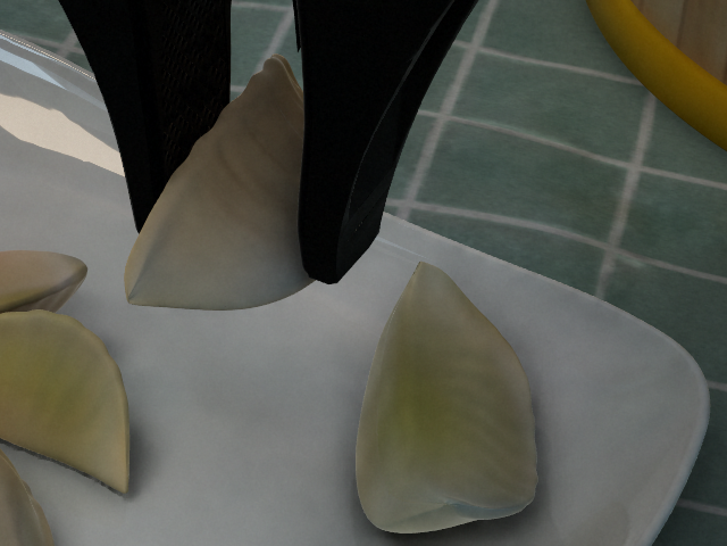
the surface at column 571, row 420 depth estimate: 0.500 m
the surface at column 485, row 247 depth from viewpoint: 0.561 m
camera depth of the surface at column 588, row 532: 0.472 m
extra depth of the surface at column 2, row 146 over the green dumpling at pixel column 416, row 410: 0.093 m
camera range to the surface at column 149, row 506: 0.480 m
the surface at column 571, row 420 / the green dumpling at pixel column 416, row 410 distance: 0.041 m
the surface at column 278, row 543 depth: 0.475 m
